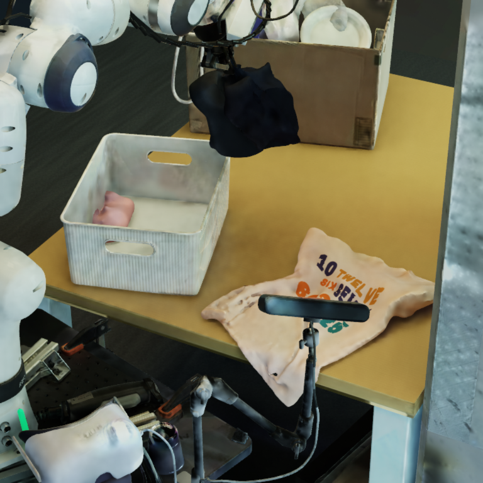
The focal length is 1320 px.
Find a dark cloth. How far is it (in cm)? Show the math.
Position in the image: (263, 113)
Opposite edges: (207, 120), (292, 96)
Apparent size = √((292 - 207)² + (120 - 96)²) = 88 px
Physical size ≈ 18.0 cm
Distance from the camera = focal length × physical size / apparent size = 1320 × 18.0 / 88 = 270.0 cm
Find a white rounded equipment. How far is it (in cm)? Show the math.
Position in the image: (87, 448)
Opposite edges: (33, 473), (139, 433)
Apparent size = √((139 - 33)² + (473 - 433)²) = 113 px
Physical size ≈ 17.9 cm
Distance from the camera = focal length × physical size / apparent size = 1320 × 17.9 / 113 = 209.1 cm
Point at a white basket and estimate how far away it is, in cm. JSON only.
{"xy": [162, 241], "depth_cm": 262.4}
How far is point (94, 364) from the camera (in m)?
2.494
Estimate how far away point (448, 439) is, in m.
2.433
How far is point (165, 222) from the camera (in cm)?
291.1
